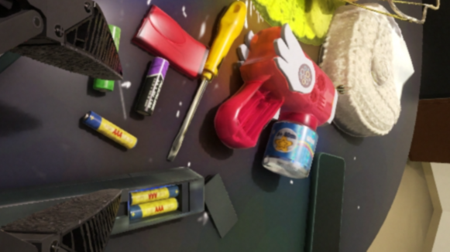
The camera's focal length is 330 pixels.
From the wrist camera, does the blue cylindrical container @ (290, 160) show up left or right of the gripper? right
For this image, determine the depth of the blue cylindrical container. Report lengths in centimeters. 34.7
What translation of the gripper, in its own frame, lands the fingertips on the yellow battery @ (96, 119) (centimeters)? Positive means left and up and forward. 3.5, 1.0, 3.7
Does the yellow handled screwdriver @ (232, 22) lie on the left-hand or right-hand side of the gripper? right
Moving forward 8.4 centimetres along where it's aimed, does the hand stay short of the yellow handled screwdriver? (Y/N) Y
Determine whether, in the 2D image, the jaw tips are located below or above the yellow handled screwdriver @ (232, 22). below
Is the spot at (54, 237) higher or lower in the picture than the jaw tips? lower
